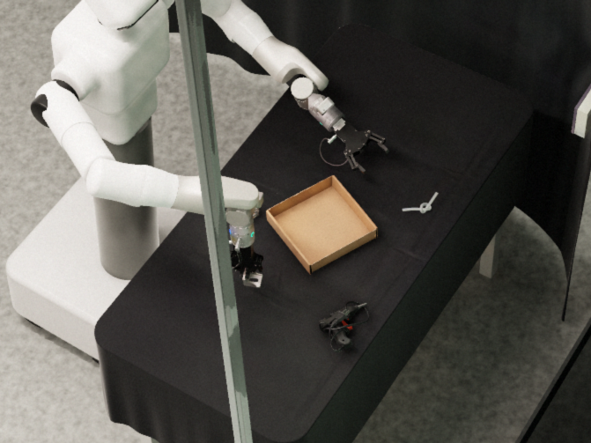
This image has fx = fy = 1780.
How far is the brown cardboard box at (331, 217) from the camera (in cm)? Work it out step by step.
Physical size ≈ 20.9 cm
Edge pixels: (285, 243), (357, 204)
Size in pixels = √((357 - 285)² + (243 - 204)²) = 82 px
Depth = focal length · physical size / size in pixels = 1780 · 20.9 / 82 = 453.7 cm
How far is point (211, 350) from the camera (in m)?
4.249
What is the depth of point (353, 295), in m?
4.323
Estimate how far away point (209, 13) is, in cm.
455.2
